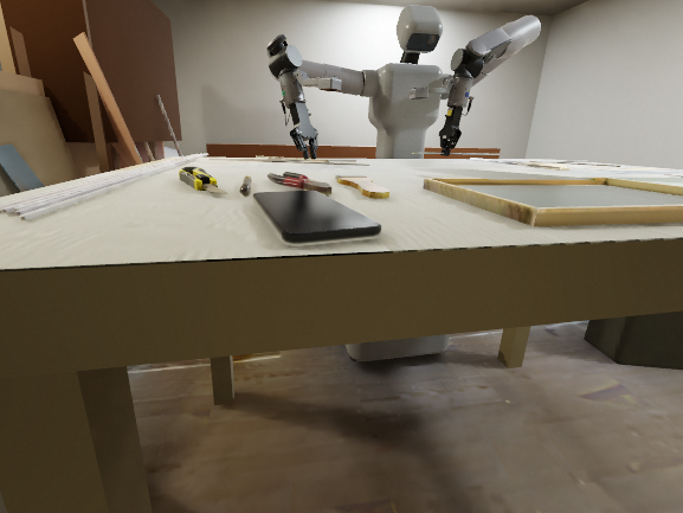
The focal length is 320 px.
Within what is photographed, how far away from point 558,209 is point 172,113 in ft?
8.609

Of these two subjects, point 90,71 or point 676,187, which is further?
point 90,71

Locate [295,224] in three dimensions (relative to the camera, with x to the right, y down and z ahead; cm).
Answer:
(-3.6, -2.5, 23.0)

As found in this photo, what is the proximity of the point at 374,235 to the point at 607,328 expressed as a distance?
1.935m

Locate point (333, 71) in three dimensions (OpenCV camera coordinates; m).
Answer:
(-0.039, -0.689, 1.112)

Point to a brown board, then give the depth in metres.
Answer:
[128,149], 1.443 metres

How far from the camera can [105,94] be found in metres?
1.275

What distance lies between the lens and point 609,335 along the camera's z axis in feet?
5.467

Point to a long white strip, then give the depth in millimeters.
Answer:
(32, 216), 249 millimeters

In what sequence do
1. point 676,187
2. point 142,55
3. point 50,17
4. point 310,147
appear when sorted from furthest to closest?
point 142,55
point 50,17
point 310,147
point 676,187

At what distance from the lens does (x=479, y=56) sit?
871 mm

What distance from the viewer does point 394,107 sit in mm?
1189

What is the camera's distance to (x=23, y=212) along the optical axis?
0.257 metres

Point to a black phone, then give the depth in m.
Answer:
[327,216], 0.258 m

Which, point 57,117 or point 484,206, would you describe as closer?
point 484,206

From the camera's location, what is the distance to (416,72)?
45.75 inches

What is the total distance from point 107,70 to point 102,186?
1522mm

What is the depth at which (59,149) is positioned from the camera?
1314 mm

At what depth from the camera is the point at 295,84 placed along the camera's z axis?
783 mm

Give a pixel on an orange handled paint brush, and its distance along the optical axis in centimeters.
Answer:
(378, 192), 38.6 centimeters

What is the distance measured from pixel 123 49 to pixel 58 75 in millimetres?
401
